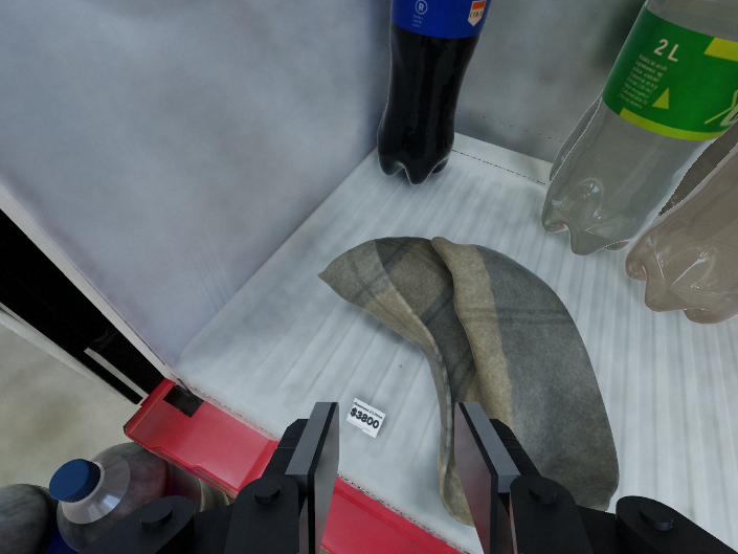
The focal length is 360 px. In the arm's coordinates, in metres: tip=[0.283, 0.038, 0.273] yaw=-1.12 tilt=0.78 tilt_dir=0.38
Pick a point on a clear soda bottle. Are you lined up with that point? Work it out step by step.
Clear soda bottle: pixel (688, 79)
Spot straight below the gripper: (370, 510)
Offset right in the picture ≈ 0.184 m
Offset up in the picture ≈ 0.204 m
Picture right, in the arm's axes = (cos(yaw), sin(yaw)) = (cos(-1.12), sin(-1.12)) = (0.436, -0.900)
Picture up, in the arm's axes = (-sin(yaw), cos(yaw)) = (0.900, 0.436)
Move = offset right * picture right + offset up * picture up = 0.184 * (0.436, -0.900) + 0.204 * (0.900, 0.436) = (0.264, -0.077) m
Target = tip + move = (0.283, 0.038) + (0.264, -0.077) = (0.547, -0.039) m
Length of the move = sqrt(0.264^2 + (-0.077)^2) = 0.275 m
Lined up (within 0.02 m)? 0.275 >= 0.02, so no
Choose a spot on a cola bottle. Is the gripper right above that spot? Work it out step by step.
Cola bottle: pixel (441, 9)
Spot straight below the gripper: (370, 510)
Offset right in the picture ≈ 0.034 m
Offset up in the picture ≈ 0.293 m
Picture right, in the arm's axes = (cos(yaw), sin(yaw)) = (cos(-1.12), sin(-1.12)) = (0.436, -0.900)
Picture up, in the arm's axes = (-sin(yaw), cos(yaw)) = (0.900, 0.436)
Move = offset right * picture right + offset up * picture up = 0.034 * (0.436, -0.900) + 0.293 * (0.900, 0.436) = (0.279, 0.097) m
Target = tip + move = (0.283, 0.038) + (0.279, 0.097) = (0.562, 0.135) m
Length of the move = sqrt(0.279^2 + 0.097^2) = 0.295 m
Lined up (within 0.02 m)? 0.295 >= 0.02, so no
